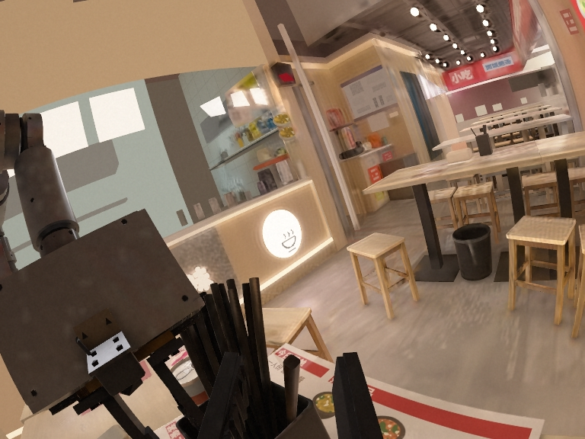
What distance separates the chopstick at (289, 393) from the black waste bin at (470, 264), in millimeters? Just the number.
1781
What distance separates the spot at (557, 326) from the spot at (34, 343), in millimeters? Just the number.
1621
What distance separates the spot at (440, 420) from the spot at (449, 279), in millimeters? Just the number.
1722
What distance separates the spot at (408, 277) from the spot at (456, 327), in millimeters? Just the number.
451
Tell me whether the spot at (449, 279) is closer to the camera than the chopstick at (289, 393).
no
Compute the depth of the black waste bin at (470, 264) in camera coordinates. Report lengths in millimeters. Just the number.
1496
